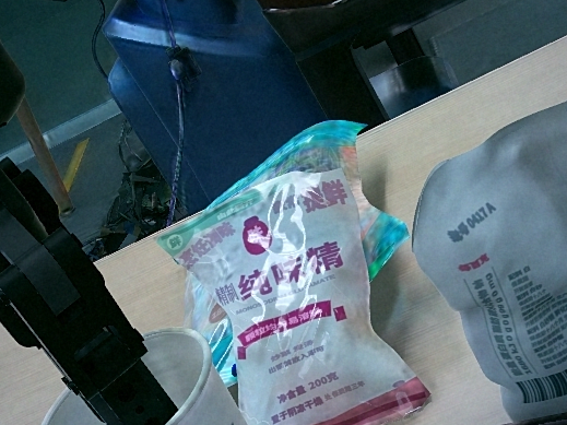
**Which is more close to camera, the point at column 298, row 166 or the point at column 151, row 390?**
point at column 151, row 390

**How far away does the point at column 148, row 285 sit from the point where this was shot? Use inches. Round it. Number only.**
35

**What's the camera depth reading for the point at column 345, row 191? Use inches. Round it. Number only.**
26

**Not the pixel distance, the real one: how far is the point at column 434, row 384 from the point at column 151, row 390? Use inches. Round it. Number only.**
11

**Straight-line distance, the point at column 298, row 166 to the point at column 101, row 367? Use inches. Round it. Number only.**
17

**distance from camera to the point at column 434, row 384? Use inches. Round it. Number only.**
24

